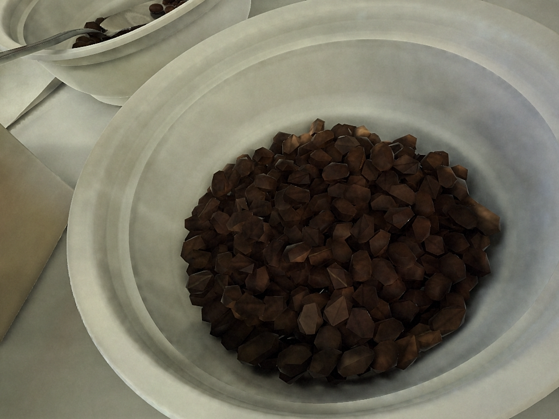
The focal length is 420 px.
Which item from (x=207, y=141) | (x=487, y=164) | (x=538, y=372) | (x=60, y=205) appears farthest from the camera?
(x=60, y=205)

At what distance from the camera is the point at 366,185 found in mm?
149

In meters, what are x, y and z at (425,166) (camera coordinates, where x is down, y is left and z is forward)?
(-0.015, -0.052, 0.147)

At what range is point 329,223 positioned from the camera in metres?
0.143

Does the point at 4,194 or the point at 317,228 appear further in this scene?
the point at 4,194

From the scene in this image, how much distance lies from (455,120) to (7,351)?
20.0 centimetres

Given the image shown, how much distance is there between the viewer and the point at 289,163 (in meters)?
0.163

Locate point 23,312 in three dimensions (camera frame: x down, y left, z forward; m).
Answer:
(0.044, 0.110, 0.179)

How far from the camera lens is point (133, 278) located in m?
0.123

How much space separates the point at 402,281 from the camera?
131 mm

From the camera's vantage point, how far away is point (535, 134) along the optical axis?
0.127 metres

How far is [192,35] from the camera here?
203 millimetres

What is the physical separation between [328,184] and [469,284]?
0.058 m

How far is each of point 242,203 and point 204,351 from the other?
54 millimetres

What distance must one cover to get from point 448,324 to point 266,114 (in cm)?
11.1

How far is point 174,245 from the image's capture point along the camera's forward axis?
15.5 cm

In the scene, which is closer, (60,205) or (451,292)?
(451,292)
